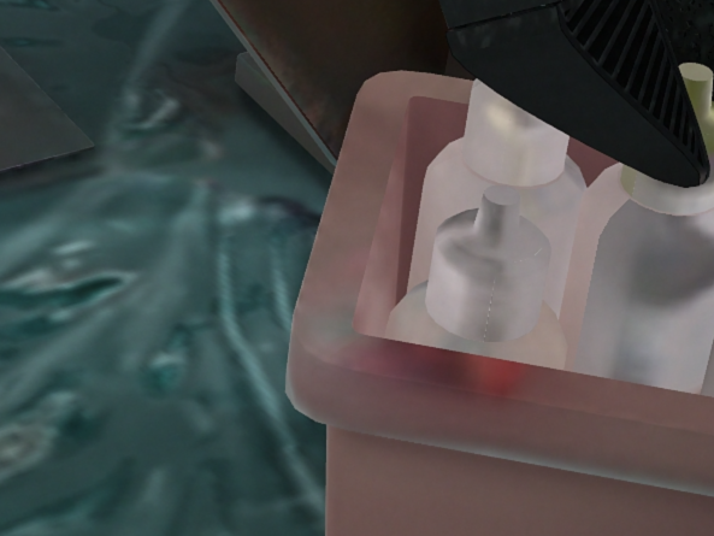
Prompt: What's the z-distance of the surface at (106, 19) from the camera, in centimetres? Roughly is fine. Answer in JSON.
Response: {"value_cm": 71}

Prompt: How far does the camera sit from the surface at (712, 298), in centimetres? Roughly is fine. Answer in JSON.
Response: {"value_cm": 48}

Prompt: closer to camera: the surface at (77, 66) or the surface at (710, 252)? Answer in JSON.
Response: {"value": "surface at (710, 252)"}

Prompt: Which is farther away in this picture, the surface at (487, 396) or the surface at (393, 15)? Answer in JSON.
Response: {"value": "surface at (393, 15)"}

Prompt: Does the surface at (651, 202) lie beyond 82 centimeters of the camera? Answer in JSON.
Response: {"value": false}

Prompt: How far apart, point to point, are the surface at (712, 298) and the surface at (77, 66), in centimetres? Roughly is fine. Answer in JSON.
Response: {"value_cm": 26}

Prompt: What distance is there between the surface at (651, 202) and the surface at (487, 396), in centimetres? Roughly is fine. Answer in JSON.
Response: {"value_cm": 6}

Prompt: Using depth, how far is the surface at (393, 15) from the surface at (106, 19), in centimetres? Roughly is fine. Answer in JSON.
Response: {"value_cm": 12}

